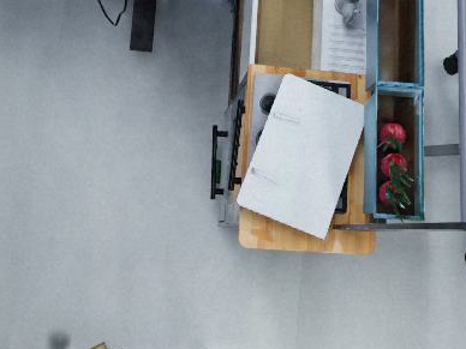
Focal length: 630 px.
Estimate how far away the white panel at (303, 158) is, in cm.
134.6
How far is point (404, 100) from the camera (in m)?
1.278
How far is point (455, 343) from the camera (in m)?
1.918
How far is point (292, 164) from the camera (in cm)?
131.2
